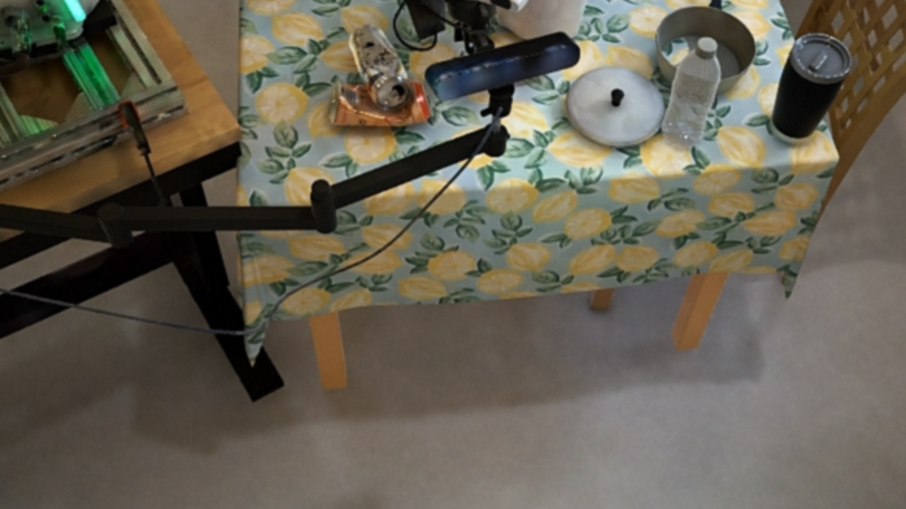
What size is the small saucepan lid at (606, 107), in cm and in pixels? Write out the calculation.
Real size ≈ 15.2 cm
Opposite edges: (565, 107), (664, 107)
Apparent size = 664 - 565 = 99 px
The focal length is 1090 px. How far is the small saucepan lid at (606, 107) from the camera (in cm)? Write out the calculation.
Depth = focal length * real size / apparent size = 1090 * 15.2 / 99 = 167.4 cm
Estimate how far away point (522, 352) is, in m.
2.267
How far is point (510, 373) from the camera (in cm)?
223.7
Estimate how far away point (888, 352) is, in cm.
235.0
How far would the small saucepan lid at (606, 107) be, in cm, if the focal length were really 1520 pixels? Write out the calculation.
Depth = focal length * real size / apparent size = 1520 * 15.2 / 99 = 233.4 cm
